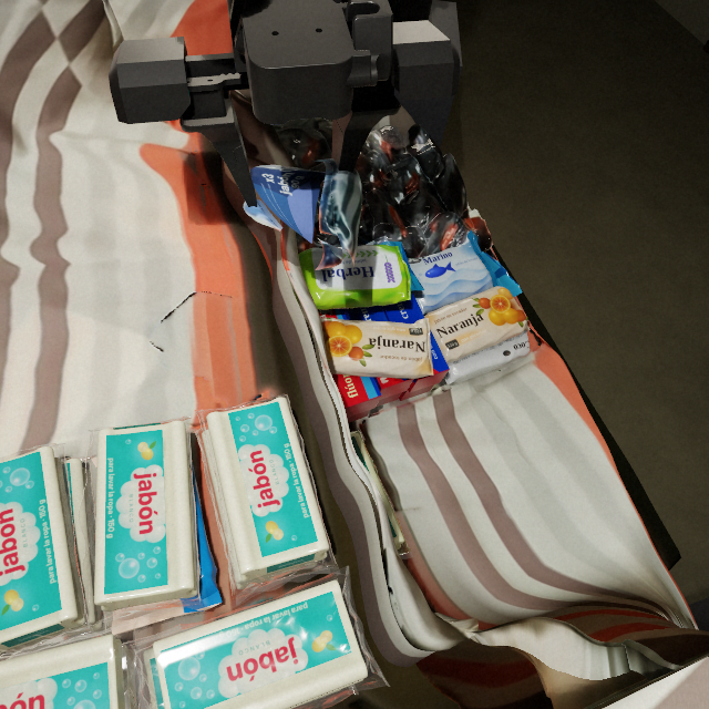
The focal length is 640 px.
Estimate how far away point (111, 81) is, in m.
0.325
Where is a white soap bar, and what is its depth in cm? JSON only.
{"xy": [123, 562], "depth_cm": 37.4}
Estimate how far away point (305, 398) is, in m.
0.504
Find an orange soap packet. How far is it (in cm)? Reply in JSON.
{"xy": [349, 338], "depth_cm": 57.0}
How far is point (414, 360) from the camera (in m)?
0.572
